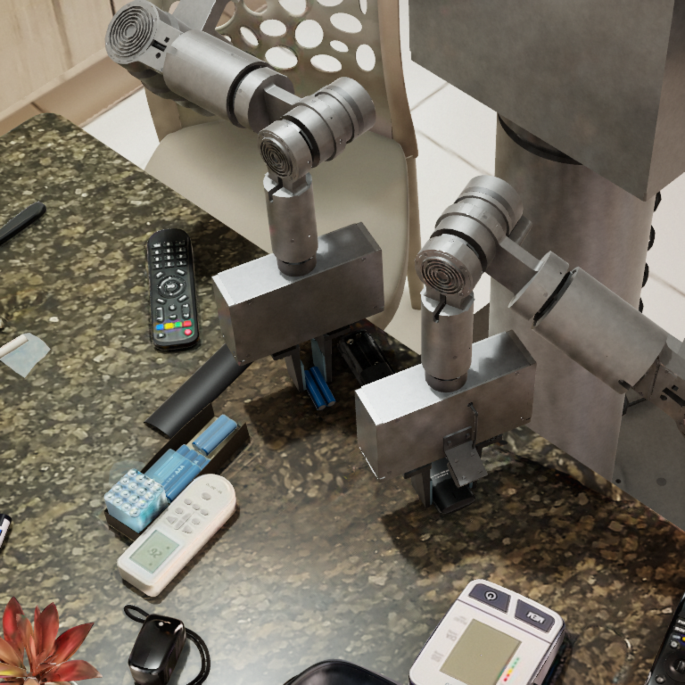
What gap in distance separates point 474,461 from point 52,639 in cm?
38.9

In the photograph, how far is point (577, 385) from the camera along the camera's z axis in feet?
4.892

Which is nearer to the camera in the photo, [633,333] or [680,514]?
[633,333]

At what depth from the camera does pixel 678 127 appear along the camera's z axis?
1.147 metres

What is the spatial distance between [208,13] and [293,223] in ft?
0.903

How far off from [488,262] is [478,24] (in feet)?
0.792

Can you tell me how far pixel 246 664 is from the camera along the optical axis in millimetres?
1211

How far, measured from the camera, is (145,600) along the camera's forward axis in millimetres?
1258

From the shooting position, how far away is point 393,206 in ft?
6.654

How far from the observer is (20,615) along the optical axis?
107.4cm

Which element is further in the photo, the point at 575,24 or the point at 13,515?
the point at 13,515

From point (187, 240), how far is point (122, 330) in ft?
0.415

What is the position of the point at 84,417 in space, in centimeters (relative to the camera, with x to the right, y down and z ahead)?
(-25.5, 7.5, 139.8)

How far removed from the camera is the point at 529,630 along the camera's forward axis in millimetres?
1179

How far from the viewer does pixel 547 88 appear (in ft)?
3.921

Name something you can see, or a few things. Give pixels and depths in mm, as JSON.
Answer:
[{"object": "black battery carton", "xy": [217, 457], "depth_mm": 1336}, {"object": "red potted plant", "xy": [49, 667], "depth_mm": 1084}, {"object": "white air conditioner remote", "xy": [135, 565], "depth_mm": 1257}, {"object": "black remote", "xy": [175, 298], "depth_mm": 1478}]

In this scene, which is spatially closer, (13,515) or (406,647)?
(406,647)

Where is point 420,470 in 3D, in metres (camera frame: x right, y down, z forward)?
(0.069, 0.113, 1.250)
